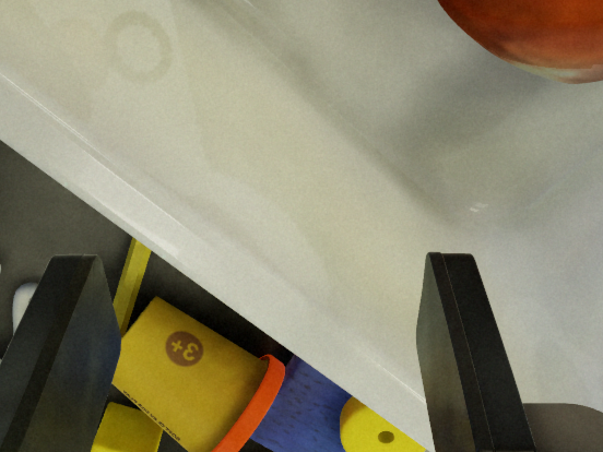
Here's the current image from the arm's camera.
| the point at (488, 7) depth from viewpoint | 6.1 inches |
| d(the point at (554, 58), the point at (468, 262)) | 3.3 inches |
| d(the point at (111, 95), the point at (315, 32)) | 3.7 inches |
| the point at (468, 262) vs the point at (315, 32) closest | the point at (468, 262) |
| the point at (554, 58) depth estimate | 6.3 inches |
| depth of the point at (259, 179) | 6.4 inches |
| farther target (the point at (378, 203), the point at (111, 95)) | the point at (378, 203) |
